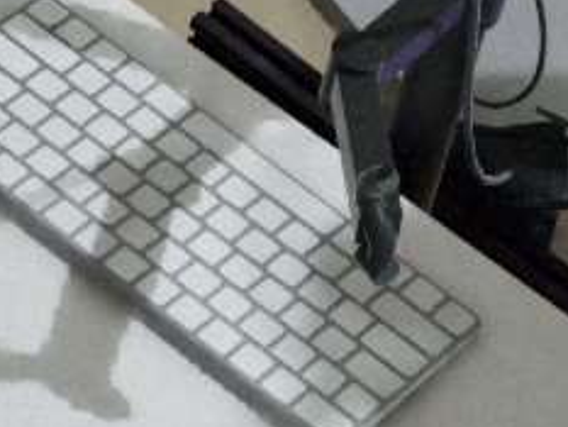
Please compute the straight-line distance between the spot at (157, 93) and the white keyboard near (293, 330). Tell me briefly.
Answer: The distance is about 0.5ft.
The spot at (566, 20) nearer to the lens than the spot at (281, 262)? Write 1 for yes and 0 for no.
Answer: 0
what is distance of the white keyboard near (293, 330) to the camera
Tell me briefly.
Answer: The camera is 5.3ft from the white keyboard near (293, 330).
How much distance separates the camera from the spot at (449, 118)? Tell me briefly.
Answer: It's roughly 5.5ft from the lens.
How much distance separates the camera from the spot at (257, 374)? Tell me briefly.
Answer: I'd say 5.2ft.
Which is nearer to the camera, would you say: the spot at (520, 67) or the spot at (157, 93)? Tell me briefly.
Answer: The spot at (157, 93), by the look of it.
From where this photo was taken, how far away is the spot at (240, 374)? Tell me briefly.
Answer: That's 5.2ft.
